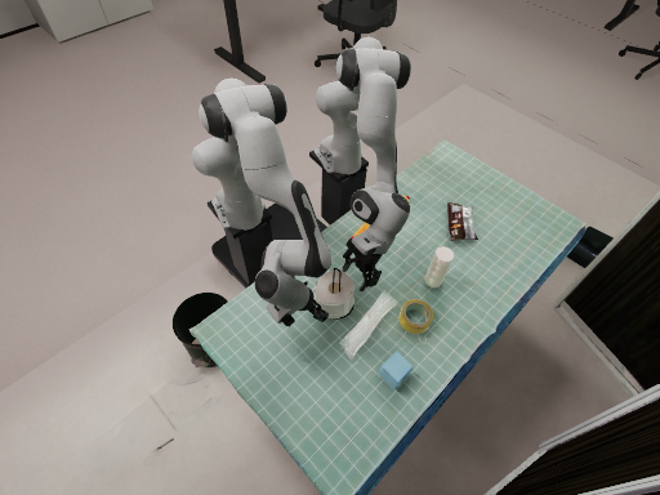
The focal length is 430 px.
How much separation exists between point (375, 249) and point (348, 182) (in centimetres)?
62.5

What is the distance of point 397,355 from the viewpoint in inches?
50.24

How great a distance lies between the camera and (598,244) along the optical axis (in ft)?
7.999

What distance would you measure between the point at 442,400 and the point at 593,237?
1.762m

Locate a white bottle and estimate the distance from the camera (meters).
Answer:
[438, 271], 1.415 meters

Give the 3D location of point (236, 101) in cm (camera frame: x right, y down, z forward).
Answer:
(-22.2, -34.8, 101.2)

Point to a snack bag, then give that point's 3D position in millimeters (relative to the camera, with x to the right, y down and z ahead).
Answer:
[465,228], at (517, -71, 1617)

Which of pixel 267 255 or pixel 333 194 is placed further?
pixel 333 194

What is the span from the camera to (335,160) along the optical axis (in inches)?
68.96

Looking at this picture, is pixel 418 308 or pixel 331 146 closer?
pixel 418 308

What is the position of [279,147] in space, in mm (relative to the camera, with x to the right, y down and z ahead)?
(-121, -237, 1011)

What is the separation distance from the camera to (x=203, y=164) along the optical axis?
4.279ft

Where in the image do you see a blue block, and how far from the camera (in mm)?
(397, 362), 1262 mm

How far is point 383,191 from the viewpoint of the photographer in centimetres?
130.6

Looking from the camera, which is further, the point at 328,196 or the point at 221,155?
the point at 328,196

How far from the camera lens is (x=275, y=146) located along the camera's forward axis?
3.282ft

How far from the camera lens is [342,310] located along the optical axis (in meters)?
1.375

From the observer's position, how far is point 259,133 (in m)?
0.977

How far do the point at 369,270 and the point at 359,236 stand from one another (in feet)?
0.428

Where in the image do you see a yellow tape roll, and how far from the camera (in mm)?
(423, 306), 1405 mm

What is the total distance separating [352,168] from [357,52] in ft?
2.050
